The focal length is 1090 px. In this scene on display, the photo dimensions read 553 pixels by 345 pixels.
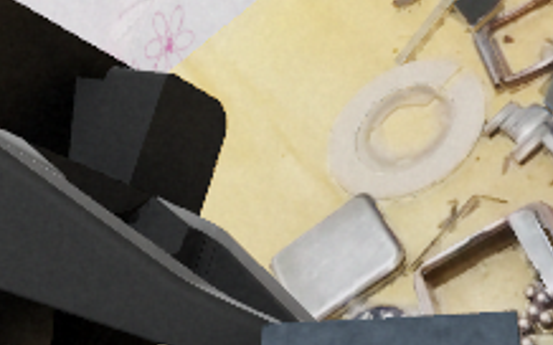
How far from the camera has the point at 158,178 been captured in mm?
198

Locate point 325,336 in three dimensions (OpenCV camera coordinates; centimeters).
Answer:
(0.5, 1.8, 12.0)

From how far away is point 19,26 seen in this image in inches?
7.76

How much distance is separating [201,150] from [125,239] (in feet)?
0.206

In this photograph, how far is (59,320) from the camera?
0.192m

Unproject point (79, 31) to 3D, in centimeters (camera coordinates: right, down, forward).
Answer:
(-11.5, -8.3, 65.9)

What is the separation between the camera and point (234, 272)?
18.1 centimetres

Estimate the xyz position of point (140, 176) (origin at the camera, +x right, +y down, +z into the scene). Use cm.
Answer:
(-2.3, 0.0, 19.5)

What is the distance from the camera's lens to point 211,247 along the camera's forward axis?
0.187m

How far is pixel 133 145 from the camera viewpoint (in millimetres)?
195

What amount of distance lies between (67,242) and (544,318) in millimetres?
136

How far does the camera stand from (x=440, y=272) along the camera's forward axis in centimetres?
27.1

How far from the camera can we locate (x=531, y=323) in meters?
0.249

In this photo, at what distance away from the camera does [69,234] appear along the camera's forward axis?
0.477ft
